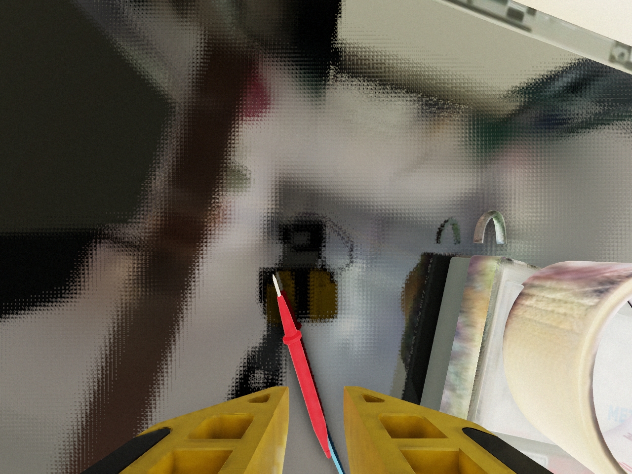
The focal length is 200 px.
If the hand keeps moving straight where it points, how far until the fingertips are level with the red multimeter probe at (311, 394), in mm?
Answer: 44 millimeters
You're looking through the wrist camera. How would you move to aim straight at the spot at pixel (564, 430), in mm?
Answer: right: 94 millimeters, down: 17 millimeters
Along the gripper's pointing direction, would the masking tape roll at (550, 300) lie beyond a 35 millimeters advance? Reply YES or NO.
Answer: NO
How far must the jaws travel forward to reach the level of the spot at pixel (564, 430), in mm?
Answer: 7 millimeters
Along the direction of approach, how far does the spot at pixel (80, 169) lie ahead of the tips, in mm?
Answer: 51 millimeters
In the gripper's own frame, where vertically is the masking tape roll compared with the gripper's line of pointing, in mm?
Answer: up: 30 millimeters
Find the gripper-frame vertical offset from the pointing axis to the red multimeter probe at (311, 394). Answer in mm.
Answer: down: 33 millimeters
